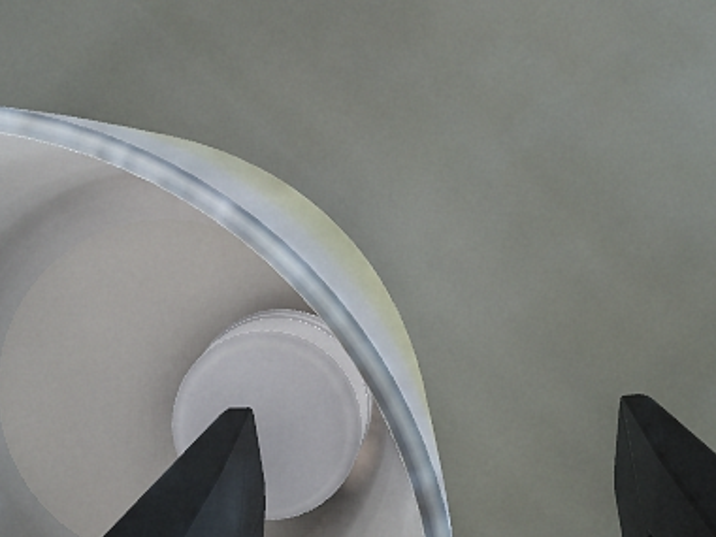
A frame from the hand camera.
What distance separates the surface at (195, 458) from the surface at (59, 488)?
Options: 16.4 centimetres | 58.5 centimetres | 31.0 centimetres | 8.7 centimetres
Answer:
8.7 centimetres
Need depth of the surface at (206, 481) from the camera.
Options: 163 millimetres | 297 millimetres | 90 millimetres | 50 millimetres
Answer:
90 millimetres
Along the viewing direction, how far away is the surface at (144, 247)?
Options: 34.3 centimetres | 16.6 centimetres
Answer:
16.6 centimetres
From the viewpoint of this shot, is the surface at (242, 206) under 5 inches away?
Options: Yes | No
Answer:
Yes
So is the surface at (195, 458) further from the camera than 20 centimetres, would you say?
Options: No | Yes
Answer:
No
